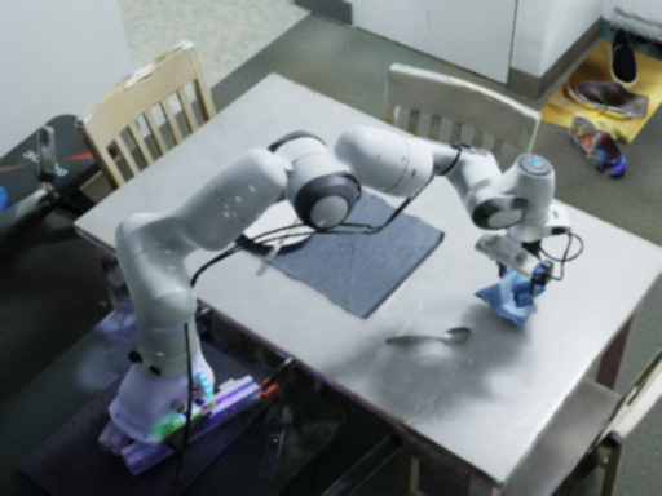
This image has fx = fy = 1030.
The chair near (159, 79) appears at a camera distance of 9.0 ft.
The spoon near (457, 336) sits 7.3 ft from the camera.
The distance from the camera to the shoe near (608, 93) comes out to 12.7 ft.
From where the picture was taken, the surface at (445, 265) is about 7.8 ft away.
Between the surface at (42, 160) and the surface at (27, 269), the one more in the foreground is the surface at (42, 160).
The z-distance from the camera to the surface at (91, 430) is 6.9 ft.
